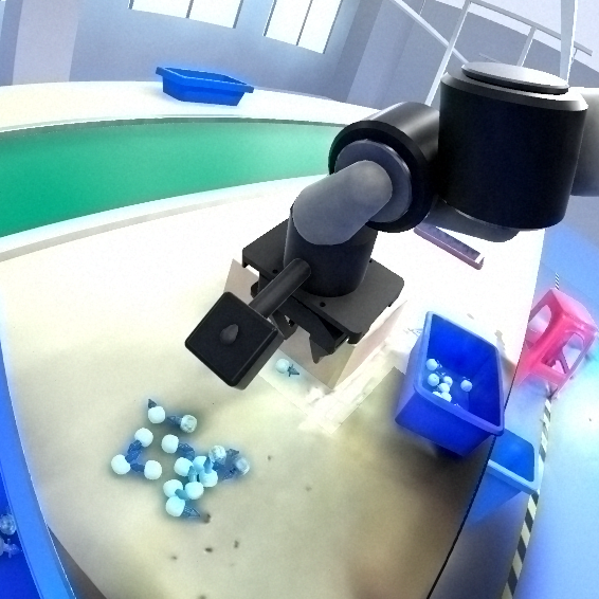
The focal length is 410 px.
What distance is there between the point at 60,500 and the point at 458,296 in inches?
24.35

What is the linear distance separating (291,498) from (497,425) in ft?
0.655

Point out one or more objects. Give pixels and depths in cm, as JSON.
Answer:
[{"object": "red stool", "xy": [570, 323], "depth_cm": 169.3}, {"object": "blue plastic bin", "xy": [482, 362], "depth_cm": 45.4}, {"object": "phone", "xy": [474, 255], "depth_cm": 80.8}]

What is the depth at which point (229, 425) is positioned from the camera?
313 millimetres

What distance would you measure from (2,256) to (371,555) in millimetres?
452

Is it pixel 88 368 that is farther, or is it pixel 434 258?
pixel 434 258

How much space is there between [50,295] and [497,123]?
15.42 inches

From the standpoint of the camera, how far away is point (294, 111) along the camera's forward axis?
1.589 metres

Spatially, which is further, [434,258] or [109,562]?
[434,258]

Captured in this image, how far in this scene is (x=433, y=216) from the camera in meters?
0.188

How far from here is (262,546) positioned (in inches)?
9.48

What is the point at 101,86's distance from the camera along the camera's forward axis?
1122 millimetres

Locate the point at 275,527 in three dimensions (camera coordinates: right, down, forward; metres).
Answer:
(-0.015, 0.158, 0.255)

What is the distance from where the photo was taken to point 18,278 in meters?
0.353

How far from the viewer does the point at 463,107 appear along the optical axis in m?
0.135

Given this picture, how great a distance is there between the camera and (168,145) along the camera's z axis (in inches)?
31.66

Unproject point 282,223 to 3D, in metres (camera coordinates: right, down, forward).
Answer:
(-0.013, -0.057, 0.308)

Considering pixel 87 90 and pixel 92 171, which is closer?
pixel 92 171
